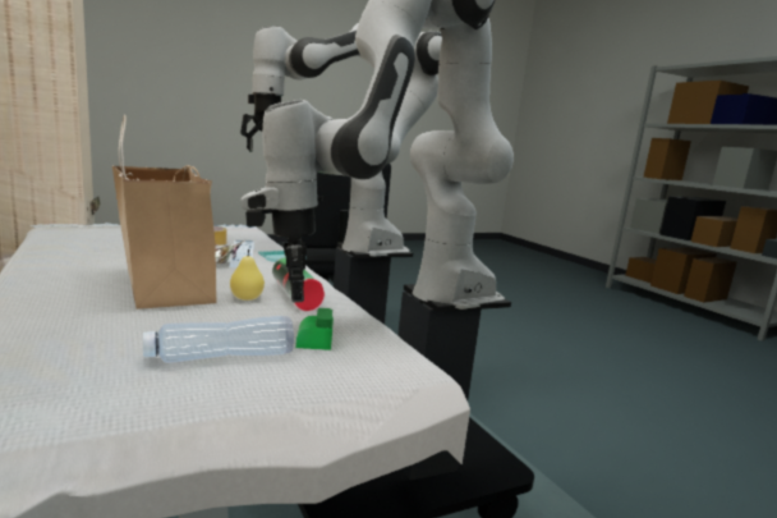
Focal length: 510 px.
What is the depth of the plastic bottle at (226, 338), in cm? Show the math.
Real size ≈ 21.2 cm
Opposite edges: (154, 344), (293, 334)
Size in the image = √((293 - 154)² + (344 - 334)²) = 139 px
Distance from the camera = focal length · real size / size in the image = 510 · 21.2 / 139 = 77.8 cm
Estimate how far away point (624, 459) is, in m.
1.92
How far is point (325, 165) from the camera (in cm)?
88.7
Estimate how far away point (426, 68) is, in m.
1.53
